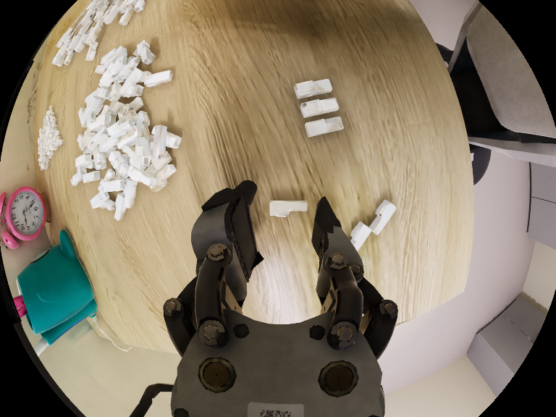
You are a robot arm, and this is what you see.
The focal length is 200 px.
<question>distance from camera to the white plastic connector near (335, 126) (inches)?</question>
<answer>4.9 in</answer>
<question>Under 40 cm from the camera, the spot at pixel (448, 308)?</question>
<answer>Nope</answer>
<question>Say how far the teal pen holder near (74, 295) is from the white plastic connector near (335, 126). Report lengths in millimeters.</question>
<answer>355 mm</answer>
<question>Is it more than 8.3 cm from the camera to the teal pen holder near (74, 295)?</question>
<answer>Yep</answer>
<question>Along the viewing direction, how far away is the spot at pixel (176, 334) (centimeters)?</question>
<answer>6.1 cm</answer>
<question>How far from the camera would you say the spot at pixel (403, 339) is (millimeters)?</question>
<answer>1040 mm</answer>
